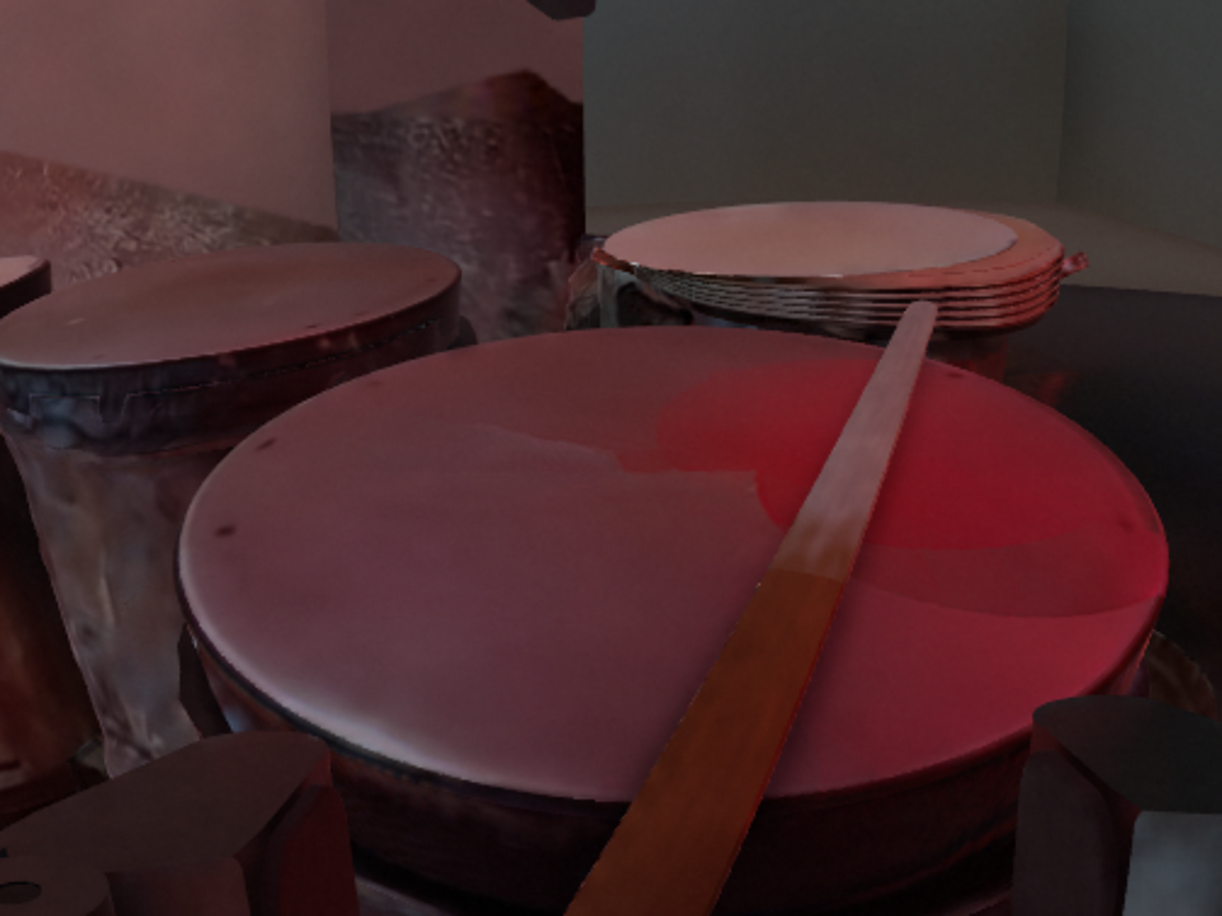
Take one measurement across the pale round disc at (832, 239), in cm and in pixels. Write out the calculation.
Actual size ≈ 38.2 cm
Edges: (607, 239), (1017, 239)
Size in pixels = 1017 - 607 = 410 px
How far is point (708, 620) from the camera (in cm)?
25.2
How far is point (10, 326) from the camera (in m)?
0.569
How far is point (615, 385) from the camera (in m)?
0.440
